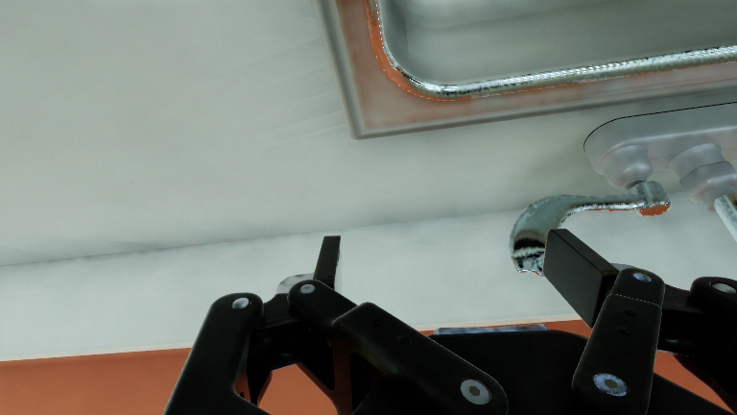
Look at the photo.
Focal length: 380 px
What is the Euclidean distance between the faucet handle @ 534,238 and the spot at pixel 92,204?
36.4 centimetres
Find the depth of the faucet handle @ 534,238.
23.0 centimetres
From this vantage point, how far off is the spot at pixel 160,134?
26.9 centimetres
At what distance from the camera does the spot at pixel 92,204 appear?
33.8 centimetres
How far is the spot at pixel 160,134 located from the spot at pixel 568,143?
30.2 centimetres
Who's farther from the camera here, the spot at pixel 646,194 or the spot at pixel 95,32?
The spot at pixel 646,194
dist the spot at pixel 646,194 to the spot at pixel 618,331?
20.6 centimetres
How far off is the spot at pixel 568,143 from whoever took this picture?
28.9 centimetres
